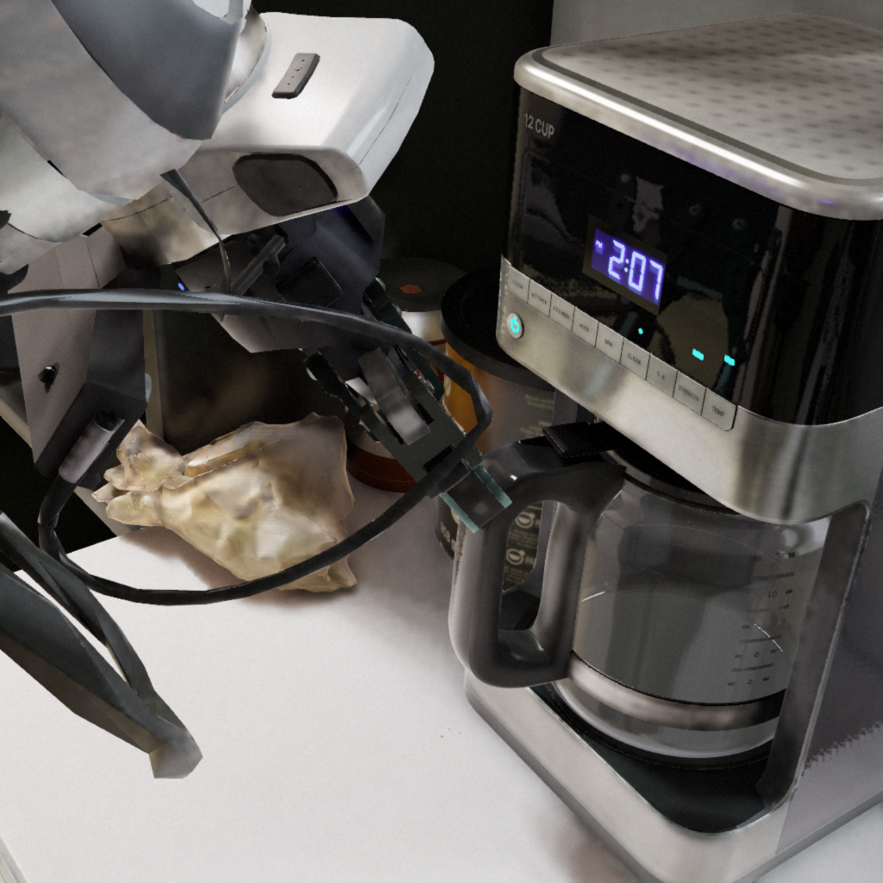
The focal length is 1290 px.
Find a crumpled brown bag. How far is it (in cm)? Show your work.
Location: (281, 497)
Edge pixels: (109, 503), (351, 493)
Size in the image = √((351 − 109)² + (503 − 493)²) = 242 px
True size ≈ 15.8 cm
Depth = focal length × true size ÷ size in the image = 1290 × 15.8 ÷ 242 = 84.2 cm
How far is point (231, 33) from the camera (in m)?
0.33
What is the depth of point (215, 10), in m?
0.33
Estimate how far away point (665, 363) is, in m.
0.52
